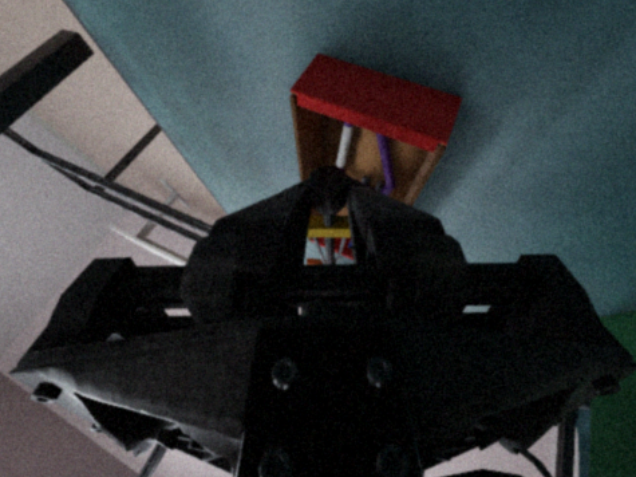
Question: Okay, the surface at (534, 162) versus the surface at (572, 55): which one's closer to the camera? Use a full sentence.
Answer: Between the surface at (534, 162) and the surface at (572, 55), the one that comes first in depth is the surface at (572, 55).

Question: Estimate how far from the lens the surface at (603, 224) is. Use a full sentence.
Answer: The surface at (603, 224) lies at roughly 0.158 m from the camera.

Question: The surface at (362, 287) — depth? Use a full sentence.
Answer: The distance between the lens and the surface at (362, 287) is 0.087 m.

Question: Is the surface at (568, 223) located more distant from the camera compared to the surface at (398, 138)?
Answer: yes

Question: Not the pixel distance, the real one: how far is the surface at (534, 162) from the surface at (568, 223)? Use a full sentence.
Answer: distance from the surface at (534, 162) to the surface at (568, 223) is roughly 0.057 m

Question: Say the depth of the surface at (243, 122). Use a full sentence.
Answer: From the viewpoint of this photo, the surface at (243, 122) is 0.230 m away.

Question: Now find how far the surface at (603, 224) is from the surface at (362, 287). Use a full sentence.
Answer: The direct distance between the surface at (362, 287) and the surface at (603, 224) works out to 0.171 m.

